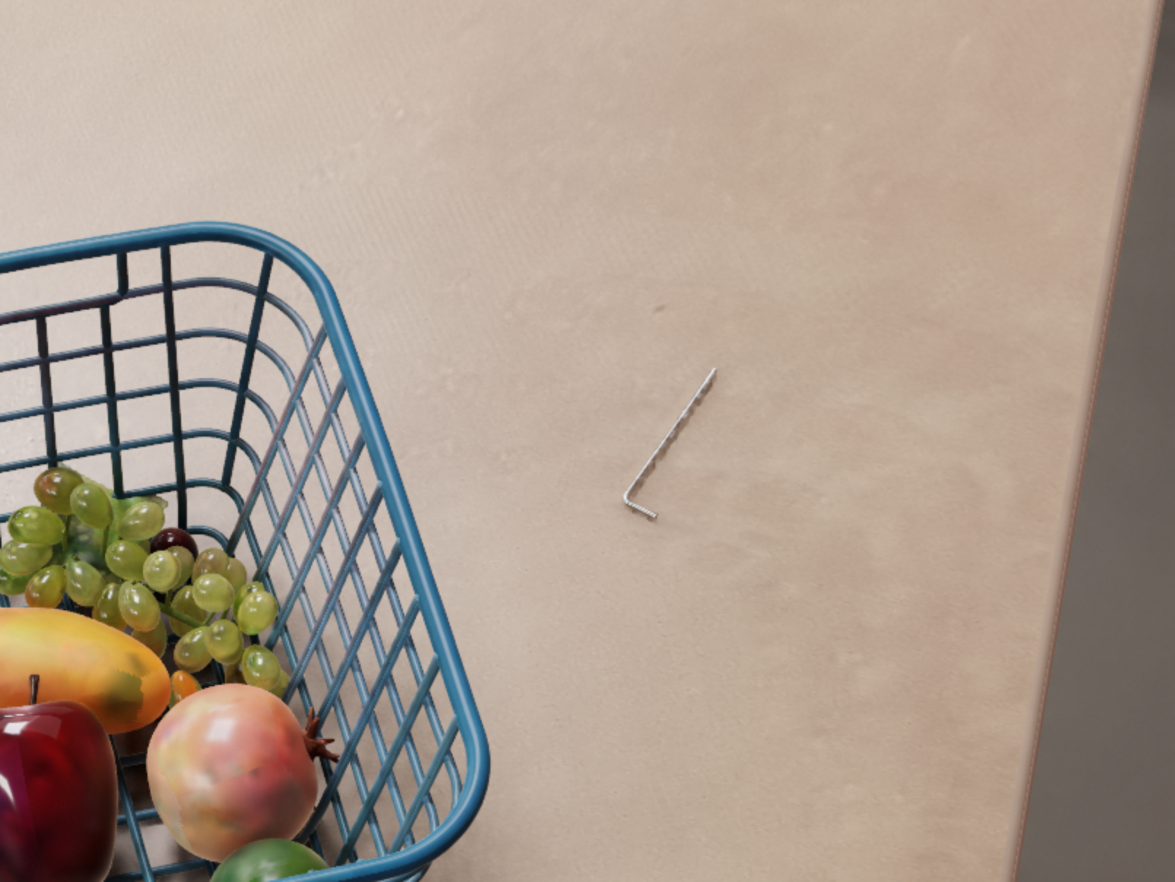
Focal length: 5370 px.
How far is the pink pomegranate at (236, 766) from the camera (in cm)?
229.7
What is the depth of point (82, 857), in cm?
227.6
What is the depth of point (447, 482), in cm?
247.0
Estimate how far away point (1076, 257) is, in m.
2.57
